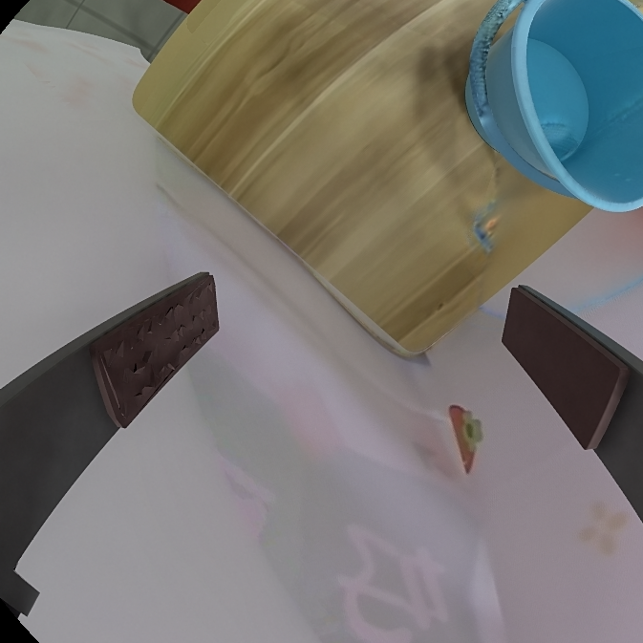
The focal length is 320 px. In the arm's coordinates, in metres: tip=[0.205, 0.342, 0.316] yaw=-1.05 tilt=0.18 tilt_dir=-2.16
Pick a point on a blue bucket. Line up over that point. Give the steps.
Blue bucket: pixel (620, 114)
Where the gripper would land: (349, 187)
Error right in the picture ≈ 0.289 m
Error up in the picture ≈ 0.138 m
Picture right, in the arm's axes = (cos(yaw), sin(yaw)) = (cos(-1.05), sin(-1.05)) = (0.498, -0.867)
Picture up, in the arm's axes = (-sin(yaw), cos(yaw)) = (0.867, 0.498)
Move = error right × picture right + error up × picture up = 0.289 × (0.498, -0.867) + 0.138 × (0.867, 0.498) = (0.264, -0.182) m
Target = tip + move = (0.205, 0.342) + (0.264, -0.182) = (0.469, 0.160) m
Distance to move = √(0.264² + (-0.182)²) = 0.321 m
Already lined up (within 0.02 m)? 0.321 ≥ 0.02, so no
